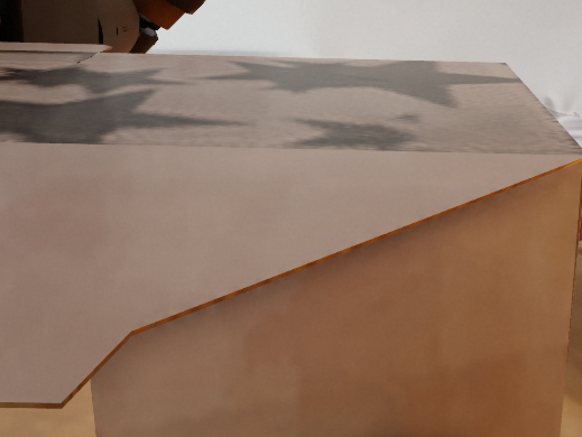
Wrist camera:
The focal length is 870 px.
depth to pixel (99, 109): 6.9 inches
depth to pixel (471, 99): 7.3 inches
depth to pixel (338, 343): 5.3 inches
